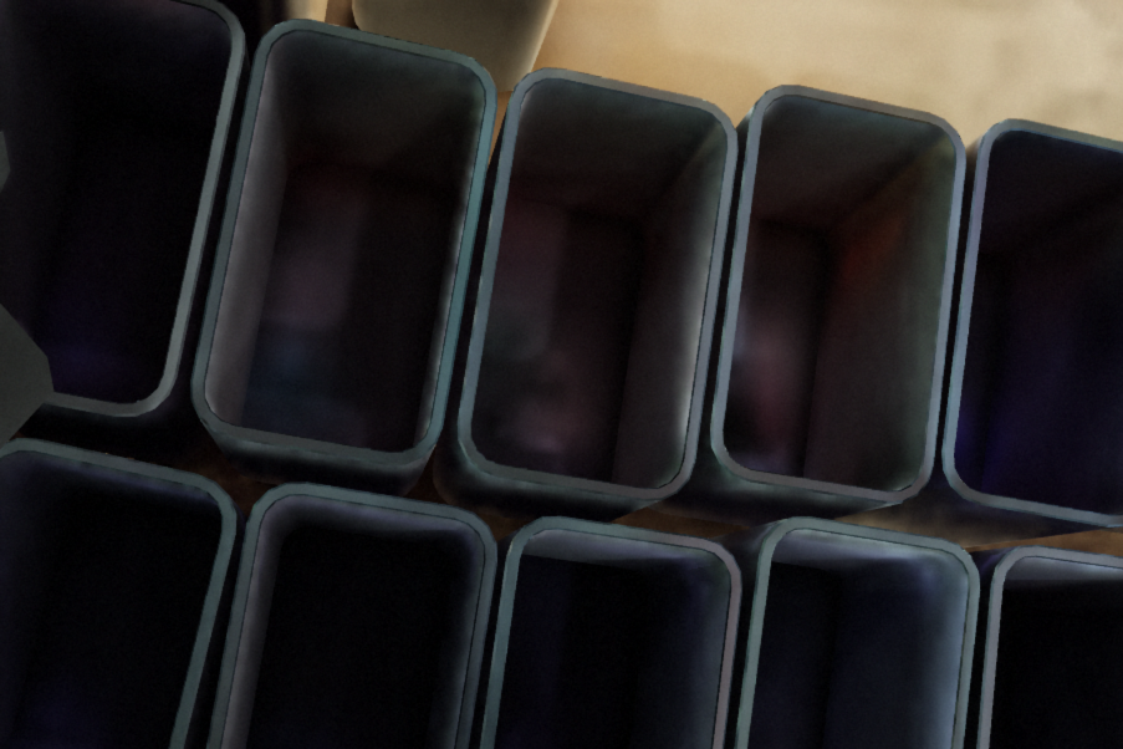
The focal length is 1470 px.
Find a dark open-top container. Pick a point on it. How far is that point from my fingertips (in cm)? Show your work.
Where the fingertips would meet: at (642, 191), depth ≈ 12.7 cm
Dark open-top container: at (342, 234), depth ≈ 23.3 cm
Forward = object depth - fingertip depth = 23.3 - 12.7 = 10.6 cm
Right of the fingertips ≈ -4.7 cm
Down from the fingertips ≈ -1.4 cm
Distance = sqrt(forward^2 + right^2 + down^2) = sqrt(10.6^2 + (-4.7)^2 + (-1.4)^2) = 11.7 cm
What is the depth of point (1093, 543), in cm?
25.4
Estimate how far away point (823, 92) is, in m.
0.195
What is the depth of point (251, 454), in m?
0.191
